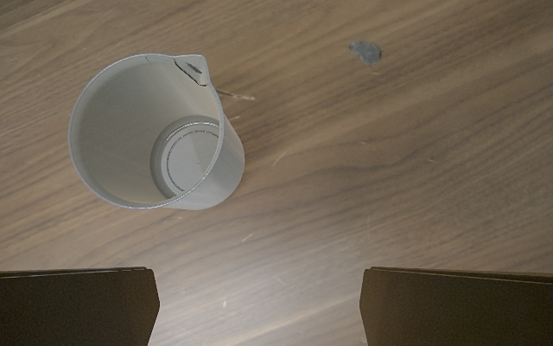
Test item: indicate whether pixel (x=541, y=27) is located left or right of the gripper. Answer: I'd say right.
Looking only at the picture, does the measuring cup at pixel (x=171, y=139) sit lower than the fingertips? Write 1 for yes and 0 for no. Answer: 0.
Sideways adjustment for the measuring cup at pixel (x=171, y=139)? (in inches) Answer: It's 2.9in to the left.
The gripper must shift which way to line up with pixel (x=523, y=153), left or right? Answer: Easy: right.
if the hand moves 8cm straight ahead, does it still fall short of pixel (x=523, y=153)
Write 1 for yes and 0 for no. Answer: 1
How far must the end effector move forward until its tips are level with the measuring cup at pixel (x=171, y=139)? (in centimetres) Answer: Roughly 19.3cm ahead of the tips.
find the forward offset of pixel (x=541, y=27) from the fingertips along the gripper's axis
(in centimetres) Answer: About 22.7cm along the axis.
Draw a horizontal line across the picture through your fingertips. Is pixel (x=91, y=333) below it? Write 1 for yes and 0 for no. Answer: 1.
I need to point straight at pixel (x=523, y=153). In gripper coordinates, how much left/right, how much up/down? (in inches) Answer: It's 6.8in to the right and 2.1in down in the gripper's frame.
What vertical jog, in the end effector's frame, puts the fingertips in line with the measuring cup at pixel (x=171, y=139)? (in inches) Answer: Shift 2.1in down.
